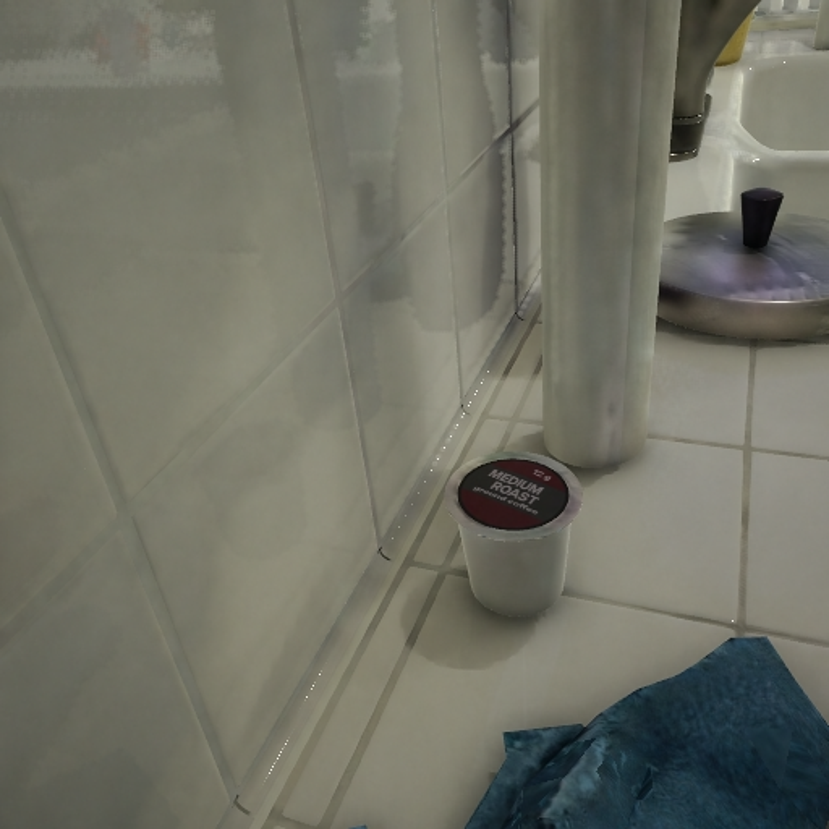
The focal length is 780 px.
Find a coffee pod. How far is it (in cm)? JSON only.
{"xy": [523, 544], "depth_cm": 26.4}
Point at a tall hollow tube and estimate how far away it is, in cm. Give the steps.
Pixel: (598, 368)
Edge pixels: (540, 233), (662, 233)
Apparent size = 662 - 540 = 122 px
Actual size ~ 4.7 cm
Depth = focal length * actual size / apparent size = 780 * 4.7 / 122 = 30.0 cm
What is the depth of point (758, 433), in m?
0.369
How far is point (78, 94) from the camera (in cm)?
14.7
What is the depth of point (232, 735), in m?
0.227
